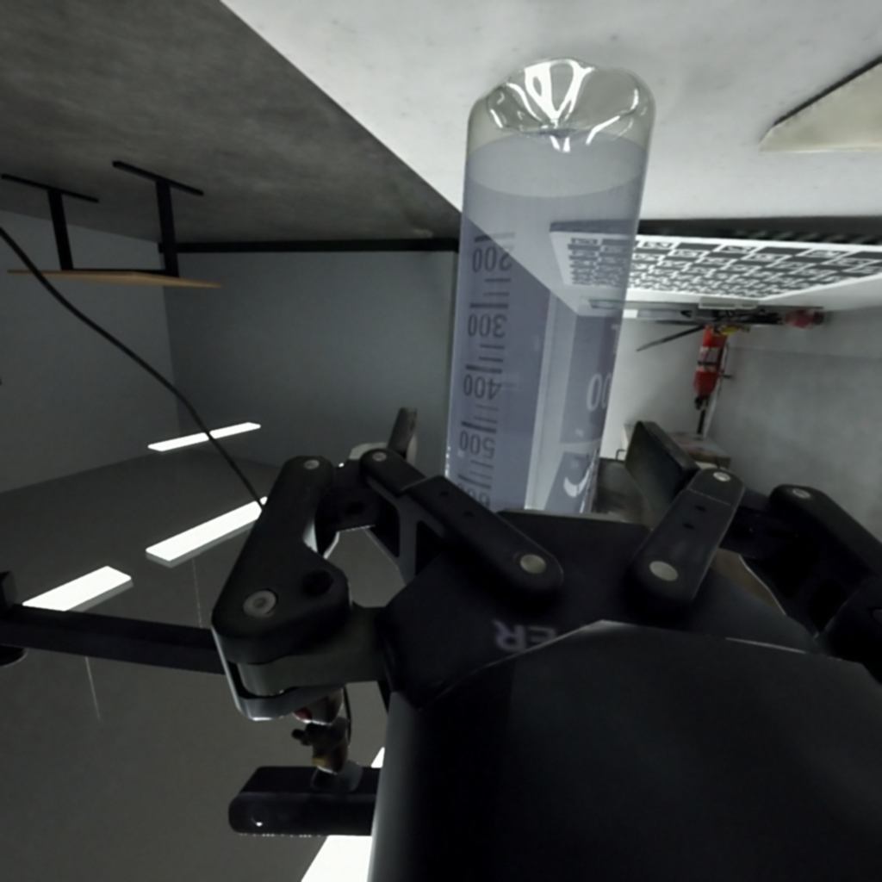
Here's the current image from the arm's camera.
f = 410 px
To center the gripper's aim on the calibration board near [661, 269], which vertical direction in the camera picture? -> Shift up, then it points at the calibration board near [661, 269].
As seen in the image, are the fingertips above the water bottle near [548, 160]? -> No.
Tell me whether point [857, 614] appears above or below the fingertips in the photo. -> In the photo, point [857, 614] is below the fingertips.
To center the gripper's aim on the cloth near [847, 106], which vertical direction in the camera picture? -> Shift up, then it points at the cloth near [847, 106].
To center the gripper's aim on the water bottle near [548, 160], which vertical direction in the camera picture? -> Shift up, then it points at the water bottle near [548, 160].
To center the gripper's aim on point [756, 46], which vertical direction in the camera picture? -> Shift up, then it points at point [756, 46].
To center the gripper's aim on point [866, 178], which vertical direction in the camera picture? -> Shift up, then it points at point [866, 178].
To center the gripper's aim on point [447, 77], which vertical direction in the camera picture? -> Shift up, then it points at point [447, 77].
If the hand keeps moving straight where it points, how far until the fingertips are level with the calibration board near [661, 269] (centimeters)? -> Roughly 35 cm.
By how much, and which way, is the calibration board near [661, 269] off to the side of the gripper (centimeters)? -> From here, 20 cm right.
